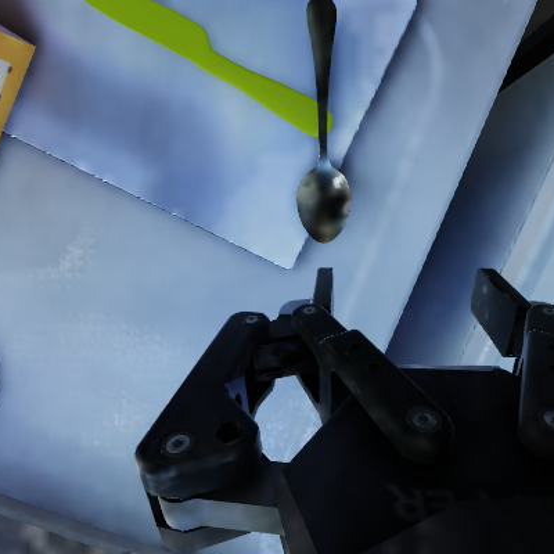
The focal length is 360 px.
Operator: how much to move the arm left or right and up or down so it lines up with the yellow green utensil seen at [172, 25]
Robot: left: 13.6 cm, up: 12.3 cm
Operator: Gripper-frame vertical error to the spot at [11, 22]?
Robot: up: 12.5 cm
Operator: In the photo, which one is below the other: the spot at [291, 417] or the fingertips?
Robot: the spot at [291, 417]
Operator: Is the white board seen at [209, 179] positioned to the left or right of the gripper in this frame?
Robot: left
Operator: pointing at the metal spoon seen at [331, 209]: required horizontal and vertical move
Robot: left: 3.4 cm, up: 1.2 cm
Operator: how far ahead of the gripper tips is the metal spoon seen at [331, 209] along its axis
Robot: 8.6 cm
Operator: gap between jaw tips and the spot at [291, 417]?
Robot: 17.0 cm
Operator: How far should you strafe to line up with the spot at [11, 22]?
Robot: left: 24.4 cm
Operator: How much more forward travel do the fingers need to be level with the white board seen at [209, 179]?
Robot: 9.7 cm
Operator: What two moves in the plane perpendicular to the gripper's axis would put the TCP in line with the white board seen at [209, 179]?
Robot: left: 11.8 cm, up: 3.0 cm
